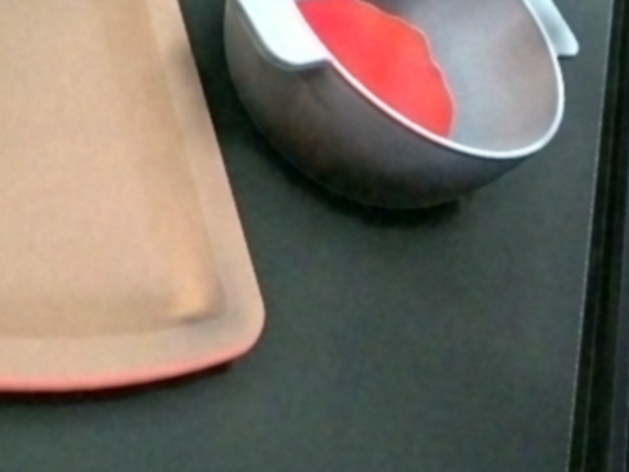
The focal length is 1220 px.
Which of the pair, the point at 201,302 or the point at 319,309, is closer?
the point at 201,302

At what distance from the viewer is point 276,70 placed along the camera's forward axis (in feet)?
1.23

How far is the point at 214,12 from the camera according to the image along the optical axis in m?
0.43

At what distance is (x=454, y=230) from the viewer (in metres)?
0.44

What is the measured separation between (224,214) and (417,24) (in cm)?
15.0

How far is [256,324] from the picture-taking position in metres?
0.34

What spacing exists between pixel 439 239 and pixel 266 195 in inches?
2.82

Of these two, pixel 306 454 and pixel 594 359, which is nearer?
pixel 306 454

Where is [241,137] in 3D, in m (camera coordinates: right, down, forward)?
(-0.024, -0.032, 0.401)

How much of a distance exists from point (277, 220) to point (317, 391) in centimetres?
6.0

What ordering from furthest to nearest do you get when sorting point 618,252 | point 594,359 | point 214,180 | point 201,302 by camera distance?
point 618,252
point 594,359
point 214,180
point 201,302

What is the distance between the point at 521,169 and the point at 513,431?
12.8 cm

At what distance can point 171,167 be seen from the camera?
0.36m

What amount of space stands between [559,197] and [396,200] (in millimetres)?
113

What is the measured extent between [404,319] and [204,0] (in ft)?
0.43

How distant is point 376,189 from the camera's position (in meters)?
0.39

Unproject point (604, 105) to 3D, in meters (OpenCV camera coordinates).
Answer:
(0.132, -0.059, 0.551)

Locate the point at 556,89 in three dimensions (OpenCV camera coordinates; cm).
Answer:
(8.5, -5.2, 42.8)

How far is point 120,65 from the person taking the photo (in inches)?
14.90

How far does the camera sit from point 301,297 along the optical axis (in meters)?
0.38

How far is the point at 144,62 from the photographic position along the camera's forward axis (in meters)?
0.38

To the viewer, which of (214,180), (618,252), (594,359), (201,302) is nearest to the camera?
(201,302)
